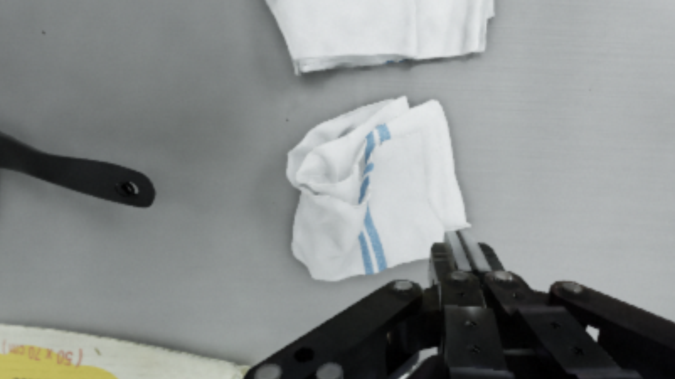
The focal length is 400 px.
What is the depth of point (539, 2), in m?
0.344
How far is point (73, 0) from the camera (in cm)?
34.9
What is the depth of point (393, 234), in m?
0.410
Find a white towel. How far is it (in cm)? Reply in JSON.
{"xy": [362, 162], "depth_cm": 35.9}
